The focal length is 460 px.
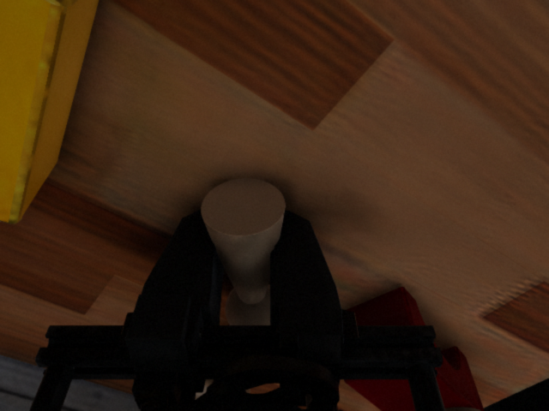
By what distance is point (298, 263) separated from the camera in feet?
0.42

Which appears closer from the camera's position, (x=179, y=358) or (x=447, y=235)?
(x=179, y=358)

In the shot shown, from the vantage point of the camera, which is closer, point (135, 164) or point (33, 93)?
point (33, 93)

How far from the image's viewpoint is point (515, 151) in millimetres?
132

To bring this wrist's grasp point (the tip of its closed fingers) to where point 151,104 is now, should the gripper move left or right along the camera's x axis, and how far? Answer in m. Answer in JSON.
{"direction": "left", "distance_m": 0.024}

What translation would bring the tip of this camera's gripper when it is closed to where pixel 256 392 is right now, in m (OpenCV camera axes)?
(0.000, 0.082, 0.074)

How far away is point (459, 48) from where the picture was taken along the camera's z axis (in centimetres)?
11.3

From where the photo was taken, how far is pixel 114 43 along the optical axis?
112 mm

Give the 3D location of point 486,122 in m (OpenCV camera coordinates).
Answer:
(0.058, -0.023, 0.126)

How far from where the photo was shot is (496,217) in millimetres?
149

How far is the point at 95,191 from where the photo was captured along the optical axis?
0.468 feet

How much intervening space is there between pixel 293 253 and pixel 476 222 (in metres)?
0.06

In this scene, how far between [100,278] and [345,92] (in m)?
0.11

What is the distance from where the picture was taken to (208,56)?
4.50 inches

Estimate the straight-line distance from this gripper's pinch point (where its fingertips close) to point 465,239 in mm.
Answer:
73

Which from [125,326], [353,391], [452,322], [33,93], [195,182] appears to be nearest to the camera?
[33,93]

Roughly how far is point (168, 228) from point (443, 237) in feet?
0.30

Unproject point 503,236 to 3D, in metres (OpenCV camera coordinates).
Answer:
(0.077, 0.011, 0.155)

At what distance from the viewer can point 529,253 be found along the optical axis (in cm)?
16.0

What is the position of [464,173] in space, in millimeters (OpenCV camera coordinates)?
(57, -10, 138)

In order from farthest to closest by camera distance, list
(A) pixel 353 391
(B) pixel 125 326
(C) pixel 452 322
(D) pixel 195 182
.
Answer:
1. (A) pixel 353 391
2. (C) pixel 452 322
3. (D) pixel 195 182
4. (B) pixel 125 326

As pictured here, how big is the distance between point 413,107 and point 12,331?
0.18 metres

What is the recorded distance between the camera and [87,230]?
0.15 meters

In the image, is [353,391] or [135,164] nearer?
[135,164]

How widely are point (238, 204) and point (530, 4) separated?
8.6 cm

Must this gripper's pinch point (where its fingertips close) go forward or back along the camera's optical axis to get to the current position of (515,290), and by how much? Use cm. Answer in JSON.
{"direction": "forward", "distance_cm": 2.2}
